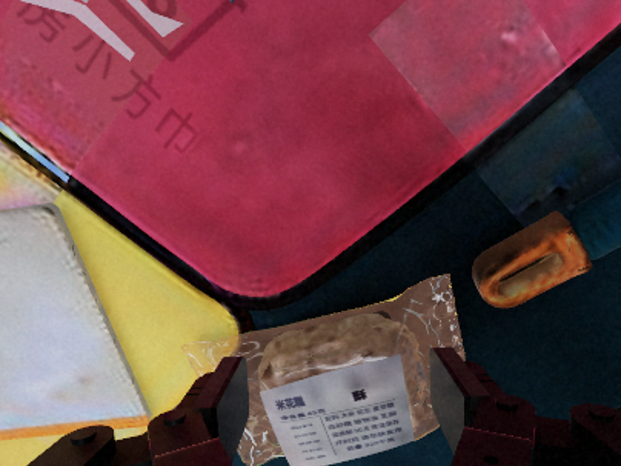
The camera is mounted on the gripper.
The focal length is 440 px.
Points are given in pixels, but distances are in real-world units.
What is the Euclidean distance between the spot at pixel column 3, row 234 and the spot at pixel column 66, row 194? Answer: roughly 3.7 cm
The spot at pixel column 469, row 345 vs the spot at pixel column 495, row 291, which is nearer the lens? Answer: the spot at pixel column 495, row 291
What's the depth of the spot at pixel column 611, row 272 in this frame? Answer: roughly 23.1 cm
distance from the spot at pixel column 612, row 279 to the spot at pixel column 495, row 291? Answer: roughly 7.7 cm
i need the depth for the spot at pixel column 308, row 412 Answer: roughly 22.3 cm
